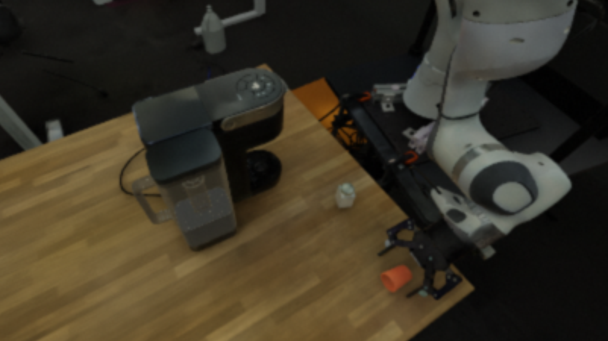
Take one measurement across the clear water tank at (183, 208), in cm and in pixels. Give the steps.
Physical size ≈ 16.3 cm
Endpoints: (147, 216), (231, 198)
Apparent size = sqrt((231 - 147)^2 + (216 - 198)^2) = 86 px
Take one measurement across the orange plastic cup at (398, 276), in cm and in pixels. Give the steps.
Physical size ≈ 6.3 cm
Endpoints: (383, 284), (410, 271)
Apparent size = sqrt((410 - 383)^2 + (284 - 271)^2) = 30 px
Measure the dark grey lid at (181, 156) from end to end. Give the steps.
Physical size ≈ 12.0 cm
Endpoints: (148, 169), (218, 143)
Apparent size = sqrt((218 - 148)^2 + (169 - 143)^2) = 75 px
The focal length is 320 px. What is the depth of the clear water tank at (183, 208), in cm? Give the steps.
Distance = focal length * physical size / apparent size = 320 * 16.3 / 86 = 60.7 cm
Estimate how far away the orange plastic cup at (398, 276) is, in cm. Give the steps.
Distance = focal length * physical size / apparent size = 320 * 6.3 / 30 = 67.2 cm
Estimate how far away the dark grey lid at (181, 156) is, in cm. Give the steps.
Distance = focal length * physical size / apparent size = 320 * 12.0 / 75 = 51.2 cm
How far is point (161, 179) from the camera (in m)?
0.503
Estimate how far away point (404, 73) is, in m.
1.114
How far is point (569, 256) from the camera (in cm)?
145.0
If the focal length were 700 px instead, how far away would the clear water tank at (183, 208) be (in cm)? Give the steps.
Distance = focal length * physical size / apparent size = 700 * 16.3 / 86 = 132.7 cm
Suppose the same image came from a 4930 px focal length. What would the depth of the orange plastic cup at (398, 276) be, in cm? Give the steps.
Distance = focal length * physical size / apparent size = 4930 * 6.3 / 30 = 1035.3 cm
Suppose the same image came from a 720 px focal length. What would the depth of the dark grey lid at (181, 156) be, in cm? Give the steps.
Distance = focal length * physical size / apparent size = 720 * 12.0 / 75 = 115.2 cm
